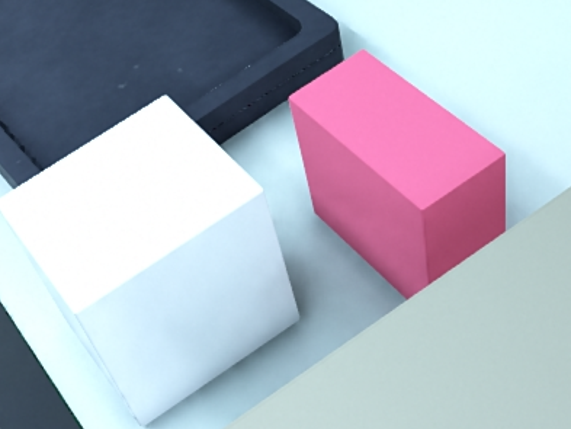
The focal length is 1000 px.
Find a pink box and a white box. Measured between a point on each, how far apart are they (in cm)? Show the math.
Pink box: pixel (390, 138), depth ≈ 33.9 cm
White box: pixel (177, 297), depth ≈ 33.7 cm
Difference across the image ≈ 9.0 cm
Depth difference = 33.9 − 33.7 = 0.2 cm
Distance = √(difference across the image² + depth difference²) = √(9.0² + 0.2²) = 9.0 cm
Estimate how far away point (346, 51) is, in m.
0.468
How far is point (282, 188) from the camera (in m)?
0.428
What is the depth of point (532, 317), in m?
0.252
